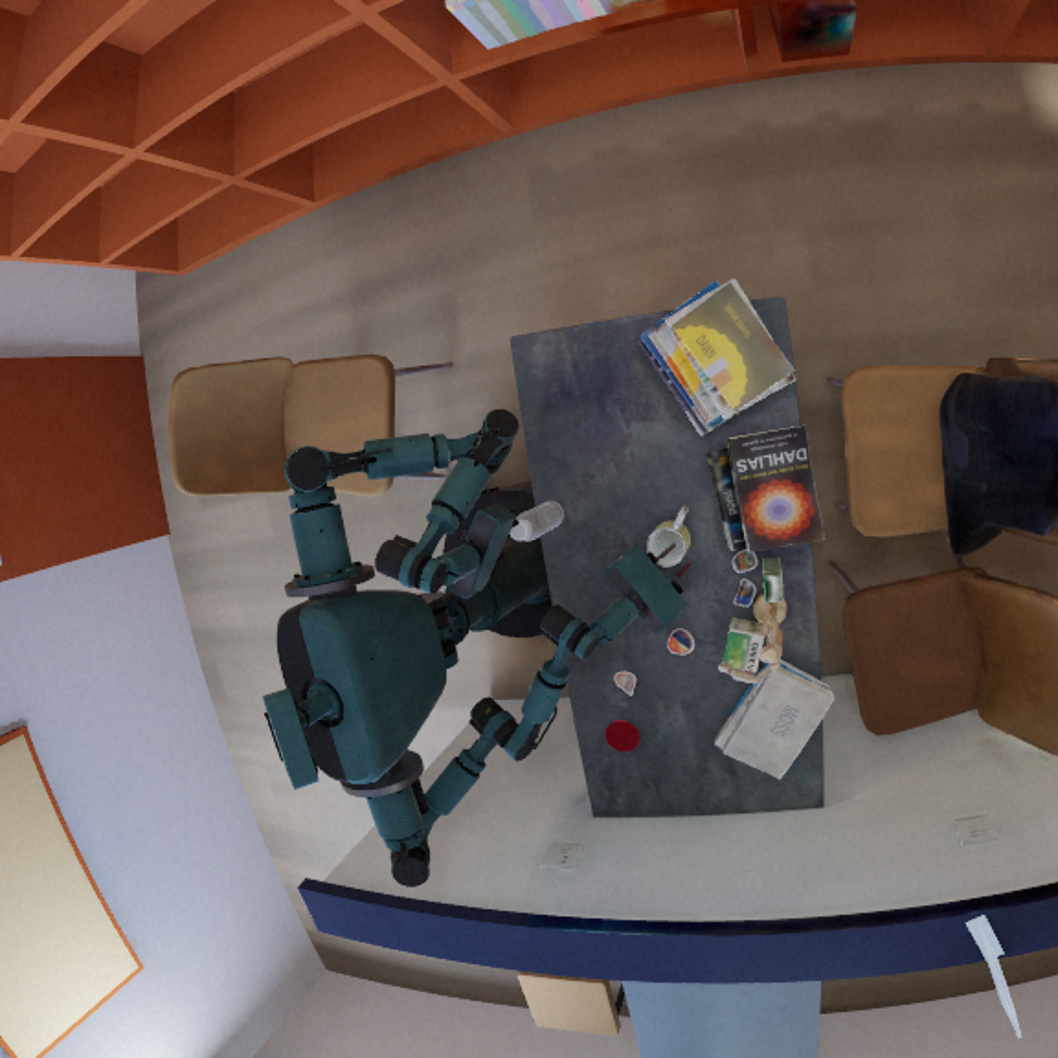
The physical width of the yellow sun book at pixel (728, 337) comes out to 0.14m.
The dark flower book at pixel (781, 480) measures 0.16m across.
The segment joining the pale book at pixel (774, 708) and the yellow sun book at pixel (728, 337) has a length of 0.76m.
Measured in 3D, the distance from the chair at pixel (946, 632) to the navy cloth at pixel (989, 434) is 0.57m.
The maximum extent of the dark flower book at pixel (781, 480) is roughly 0.23m.
